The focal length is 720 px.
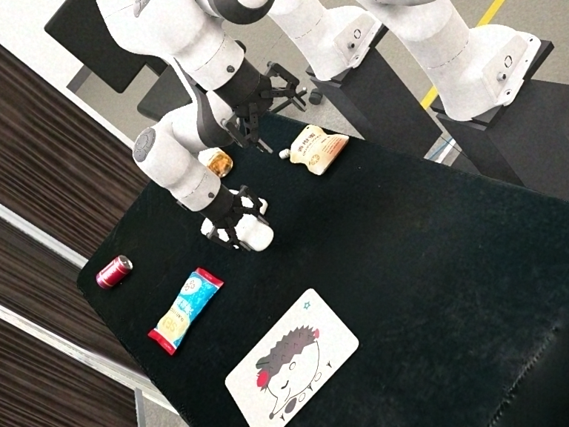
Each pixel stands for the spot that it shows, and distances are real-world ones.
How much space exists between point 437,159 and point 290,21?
3.110 ft

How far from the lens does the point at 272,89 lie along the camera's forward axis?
3.920 ft

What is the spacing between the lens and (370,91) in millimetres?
1838

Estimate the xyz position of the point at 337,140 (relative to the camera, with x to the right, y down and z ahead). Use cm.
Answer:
(12.0, -16.5, 162.3)

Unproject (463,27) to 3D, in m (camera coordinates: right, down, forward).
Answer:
(0.326, -0.340, 1.307)

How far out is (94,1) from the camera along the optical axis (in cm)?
292.3

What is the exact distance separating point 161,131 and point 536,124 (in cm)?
74.8

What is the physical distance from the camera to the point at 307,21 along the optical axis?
170.3 centimetres

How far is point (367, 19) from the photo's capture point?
1788 millimetres

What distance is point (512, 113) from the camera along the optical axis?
140.6 cm

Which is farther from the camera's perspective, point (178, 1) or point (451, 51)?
point (451, 51)

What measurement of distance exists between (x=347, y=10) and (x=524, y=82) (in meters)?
0.567

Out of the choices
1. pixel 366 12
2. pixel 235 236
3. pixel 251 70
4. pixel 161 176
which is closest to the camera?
pixel 251 70

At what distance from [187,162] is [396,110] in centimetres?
72.6

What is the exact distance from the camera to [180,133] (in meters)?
1.398

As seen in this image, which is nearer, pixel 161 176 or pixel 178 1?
pixel 178 1

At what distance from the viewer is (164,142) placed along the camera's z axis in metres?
1.358
